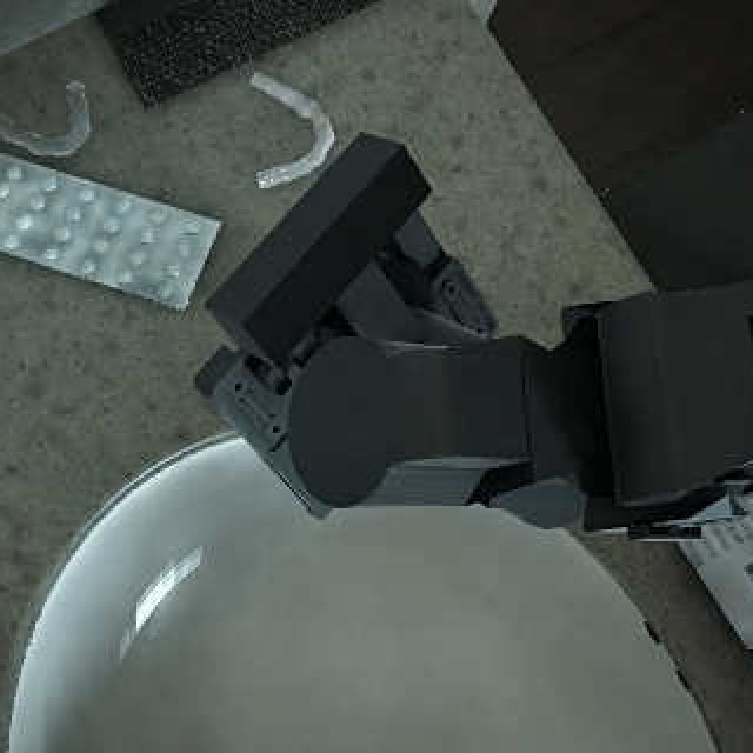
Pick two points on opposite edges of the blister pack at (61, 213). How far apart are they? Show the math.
True size ≈ 5.0 cm
Edges: (45, 265), (74, 176)
Size in the image = sqrt((74 - 45)^2 + (265 - 176)^2) = 94 px
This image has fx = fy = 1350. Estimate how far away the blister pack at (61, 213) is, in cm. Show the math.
Distance = focal length * true size / size in the image = 1350 * 5.0 / 94 = 71.8 cm
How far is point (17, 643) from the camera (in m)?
0.656
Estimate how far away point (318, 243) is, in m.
0.483
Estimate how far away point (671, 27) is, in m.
1.704
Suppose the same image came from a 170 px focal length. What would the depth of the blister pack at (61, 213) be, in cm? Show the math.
Distance = focal length * true size / size in the image = 170 * 5.0 / 94 = 9.0 cm
